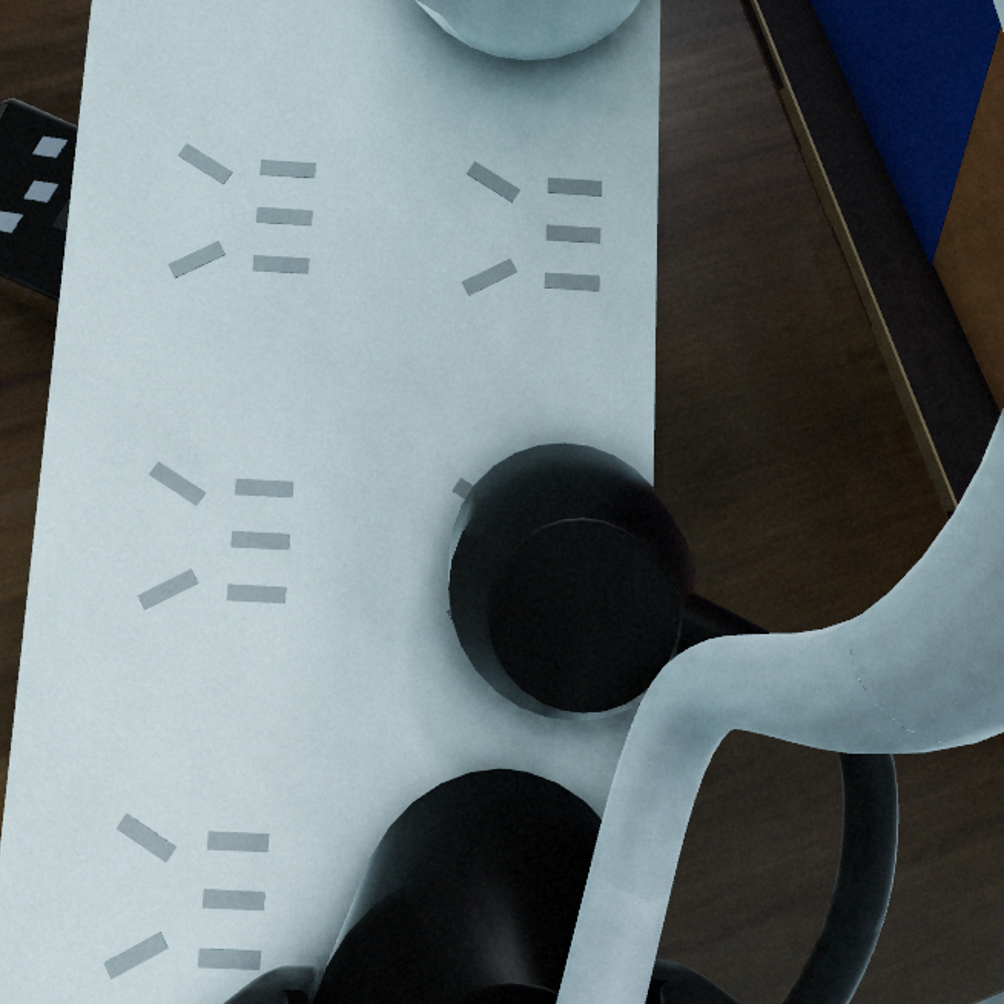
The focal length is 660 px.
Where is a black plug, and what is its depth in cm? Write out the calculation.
Pixel: (581, 521)
Edges: (480, 675), (672, 517)
Size in the image = √((672 − 480)² + (675 − 517)²) = 249 px
Physical size ≈ 2.6 cm
Depth = focal length × physical size / size in the image = 660 × 2.6 / 249 = 6.9 cm
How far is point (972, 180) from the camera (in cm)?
18.0
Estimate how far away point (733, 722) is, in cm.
4.0
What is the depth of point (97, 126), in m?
0.08
